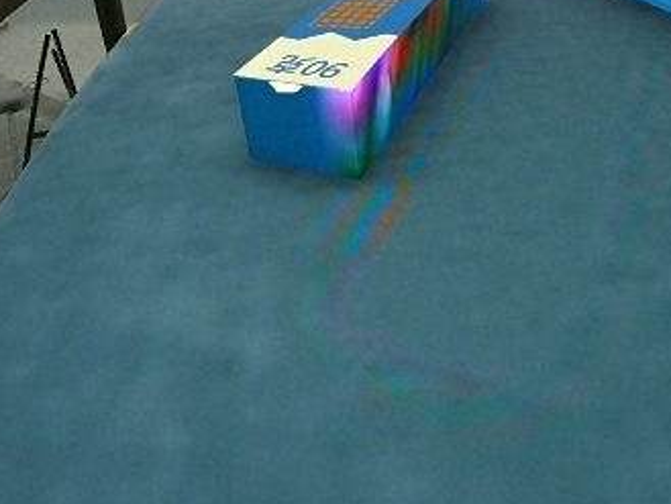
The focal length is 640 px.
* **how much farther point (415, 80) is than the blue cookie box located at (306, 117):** 2 inches
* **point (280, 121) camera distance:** 10 inches
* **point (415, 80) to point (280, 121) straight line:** 3 inches
